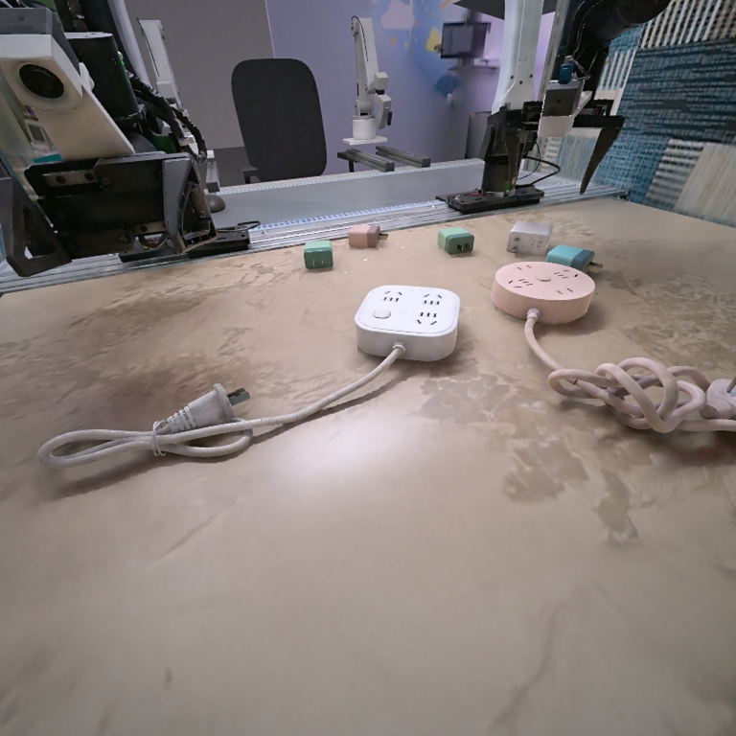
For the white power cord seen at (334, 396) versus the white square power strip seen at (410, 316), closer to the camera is the white power cord.
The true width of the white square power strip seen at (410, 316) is 3.8 inches.
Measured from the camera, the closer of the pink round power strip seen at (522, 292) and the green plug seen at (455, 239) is the pink round power strip.
